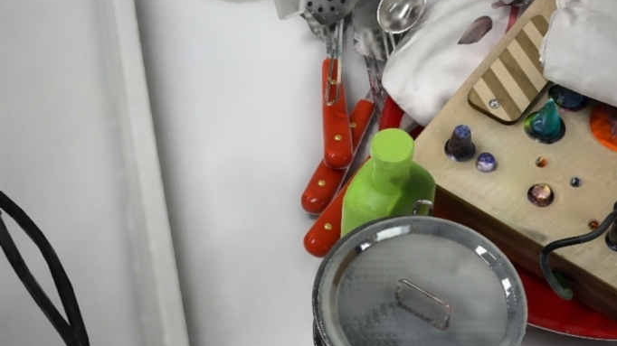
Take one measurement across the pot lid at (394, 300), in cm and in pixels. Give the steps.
Actual span ~ 10.0 cm
Endpoints: (317, 300), (526, 300)
Apparent span = 526 - 317 = 209 px
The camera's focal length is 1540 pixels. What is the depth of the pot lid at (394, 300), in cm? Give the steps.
Depth = focal length * actual span / apparent span = 1540 * 10.0 / 209 = 73.7 cm
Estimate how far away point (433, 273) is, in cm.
74.4
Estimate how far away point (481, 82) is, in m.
0.880
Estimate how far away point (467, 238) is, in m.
0.756
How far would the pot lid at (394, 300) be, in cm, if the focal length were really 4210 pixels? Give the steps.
Depth = focal length * actual span / apparent span = 4210 * 10.0 / 209 = 201.4 cm
